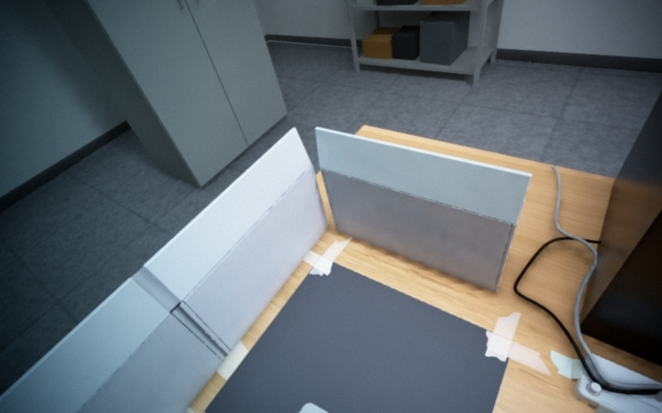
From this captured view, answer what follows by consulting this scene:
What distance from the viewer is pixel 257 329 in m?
0.673

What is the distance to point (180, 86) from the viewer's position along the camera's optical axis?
6.206ft

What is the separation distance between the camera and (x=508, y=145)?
6.568ft

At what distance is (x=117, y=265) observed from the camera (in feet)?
6.277

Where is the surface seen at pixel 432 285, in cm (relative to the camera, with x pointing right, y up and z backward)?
(19.6, -15.3, -66.9)

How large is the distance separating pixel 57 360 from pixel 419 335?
516 millimetres

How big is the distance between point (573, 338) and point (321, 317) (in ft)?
1.390

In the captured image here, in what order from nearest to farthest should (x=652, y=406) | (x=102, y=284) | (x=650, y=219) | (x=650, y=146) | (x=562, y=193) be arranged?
(x=650, y=219) → (x=652, y=406) → (x=650, y=146) → (x=562, y=193) → (x=102, y=284)

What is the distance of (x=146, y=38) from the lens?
1681 mm

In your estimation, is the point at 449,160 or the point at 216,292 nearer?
the point at 449,160

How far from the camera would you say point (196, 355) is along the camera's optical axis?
572mm

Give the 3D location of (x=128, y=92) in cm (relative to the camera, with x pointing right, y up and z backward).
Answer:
(-108.2, 60.9, -184.3)

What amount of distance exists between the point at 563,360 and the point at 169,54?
201.6cm

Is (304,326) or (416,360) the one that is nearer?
(416,360)

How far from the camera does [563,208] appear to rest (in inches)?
29.00

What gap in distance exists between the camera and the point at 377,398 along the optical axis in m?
0.548
